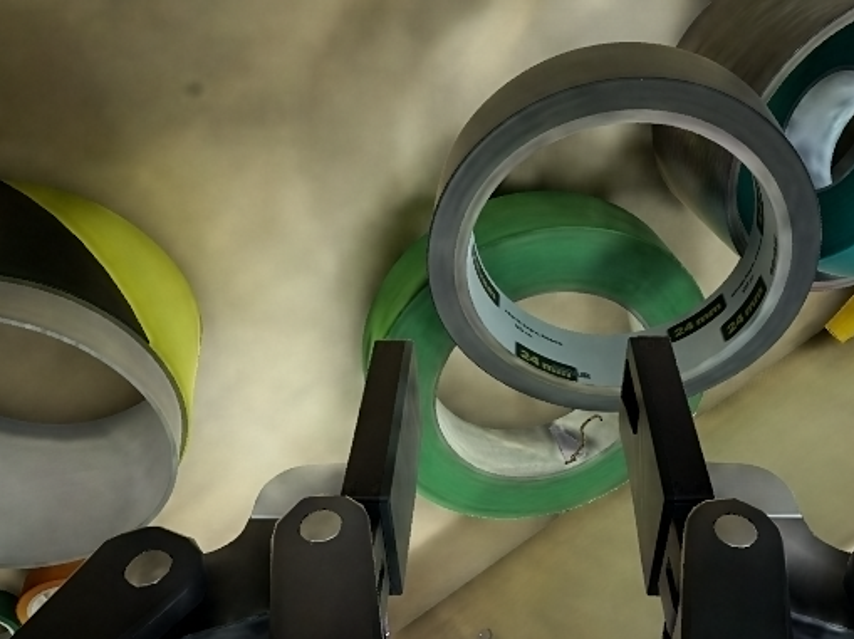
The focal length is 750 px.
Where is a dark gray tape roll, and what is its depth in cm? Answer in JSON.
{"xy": [578, 381], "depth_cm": 20.6}
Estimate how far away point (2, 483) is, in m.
0.214
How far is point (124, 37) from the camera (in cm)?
18.5
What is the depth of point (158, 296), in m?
0.198
